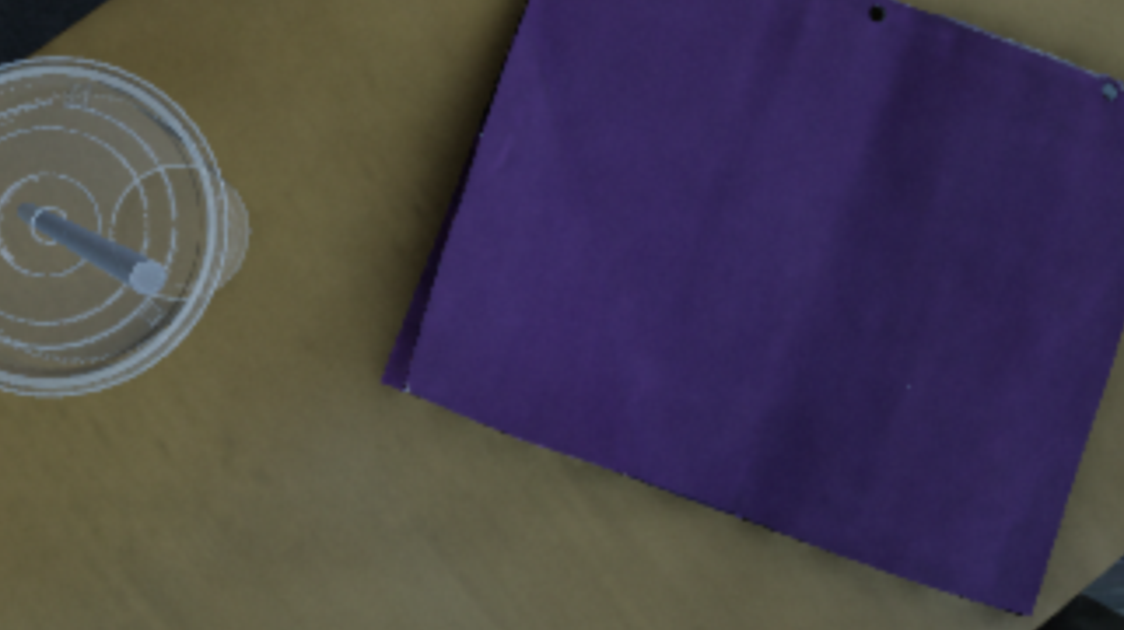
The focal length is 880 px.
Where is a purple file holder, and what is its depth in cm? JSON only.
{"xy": [744, 211], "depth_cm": 37.9}
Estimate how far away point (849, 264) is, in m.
0.380
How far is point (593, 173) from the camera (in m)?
0.375
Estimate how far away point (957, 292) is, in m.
0.370
